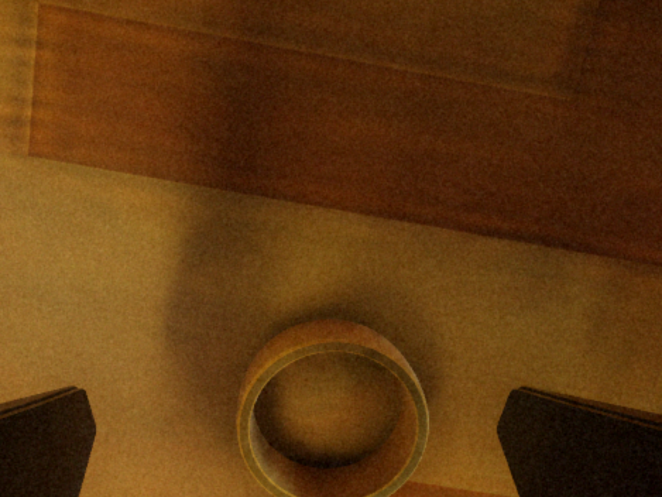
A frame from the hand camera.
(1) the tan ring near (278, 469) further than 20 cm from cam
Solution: No
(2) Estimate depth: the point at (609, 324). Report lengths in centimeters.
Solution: About 14 cm
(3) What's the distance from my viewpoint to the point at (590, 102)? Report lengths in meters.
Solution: About 0.13 m
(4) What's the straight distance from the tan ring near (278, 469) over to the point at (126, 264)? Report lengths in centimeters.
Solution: About 6 cm
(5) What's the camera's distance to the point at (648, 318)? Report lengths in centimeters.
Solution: About 14 cm
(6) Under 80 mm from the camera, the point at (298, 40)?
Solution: No
